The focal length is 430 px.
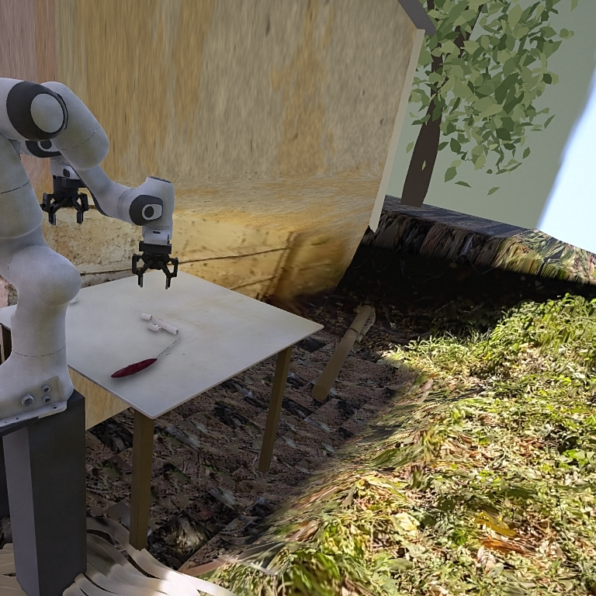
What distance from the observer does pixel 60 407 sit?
102.5 centimetres

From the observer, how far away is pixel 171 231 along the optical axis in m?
1.28

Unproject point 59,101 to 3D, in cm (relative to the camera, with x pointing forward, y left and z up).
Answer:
(81.0, 45.4, 37.4)

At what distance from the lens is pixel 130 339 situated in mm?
1400

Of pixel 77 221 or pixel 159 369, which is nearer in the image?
pixel 159 369

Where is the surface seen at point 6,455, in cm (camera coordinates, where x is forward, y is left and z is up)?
(111.0, 76.0, -41.0)

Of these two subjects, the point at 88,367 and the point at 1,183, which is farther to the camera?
the point at 88,367

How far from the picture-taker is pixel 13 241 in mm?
902

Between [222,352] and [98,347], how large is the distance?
380 mm

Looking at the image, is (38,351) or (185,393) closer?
(38,351)

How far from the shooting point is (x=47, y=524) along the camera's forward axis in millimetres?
1140

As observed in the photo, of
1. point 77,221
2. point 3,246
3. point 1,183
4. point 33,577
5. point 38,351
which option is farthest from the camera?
point 77,221

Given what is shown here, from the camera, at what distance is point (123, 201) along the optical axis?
1144 mm

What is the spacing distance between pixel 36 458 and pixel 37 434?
0.231 ft

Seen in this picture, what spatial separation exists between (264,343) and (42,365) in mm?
722

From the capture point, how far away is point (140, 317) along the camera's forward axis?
155.8 cm

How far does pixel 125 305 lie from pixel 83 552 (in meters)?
0.81

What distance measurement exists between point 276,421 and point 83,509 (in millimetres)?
875

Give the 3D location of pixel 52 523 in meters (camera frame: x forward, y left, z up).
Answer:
(1.152, 0.664, -0.610)

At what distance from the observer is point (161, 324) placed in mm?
1499

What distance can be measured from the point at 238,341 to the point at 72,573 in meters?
0.85

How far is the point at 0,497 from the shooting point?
59.69 inches

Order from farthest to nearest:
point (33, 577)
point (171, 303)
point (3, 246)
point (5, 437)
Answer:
point (171, 303), point (33, 577), point (5, 437), point (3, 246)
